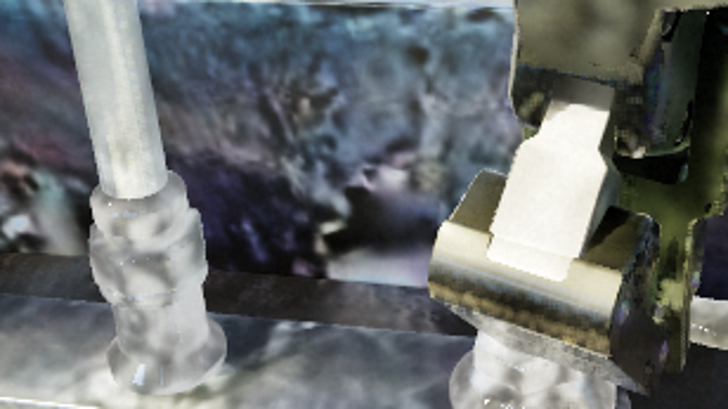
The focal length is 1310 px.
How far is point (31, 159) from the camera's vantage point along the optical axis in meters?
0.43

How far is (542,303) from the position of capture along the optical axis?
177 mm

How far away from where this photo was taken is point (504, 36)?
36.9 centimetres

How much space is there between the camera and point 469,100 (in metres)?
0.38

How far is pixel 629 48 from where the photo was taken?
0.558ft

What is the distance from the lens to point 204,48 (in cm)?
39.5

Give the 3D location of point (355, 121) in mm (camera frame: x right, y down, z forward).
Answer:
(-2, -25, 397)

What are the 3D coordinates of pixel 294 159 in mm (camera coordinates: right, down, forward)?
(-22, -14, 410)

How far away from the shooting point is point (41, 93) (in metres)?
0.42

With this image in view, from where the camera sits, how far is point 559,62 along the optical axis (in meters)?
0.18

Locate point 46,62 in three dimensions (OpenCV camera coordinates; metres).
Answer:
(-0.100, -0.045, 0.412)

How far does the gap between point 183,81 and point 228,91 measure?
0.01m

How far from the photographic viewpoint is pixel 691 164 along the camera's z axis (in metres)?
0.21
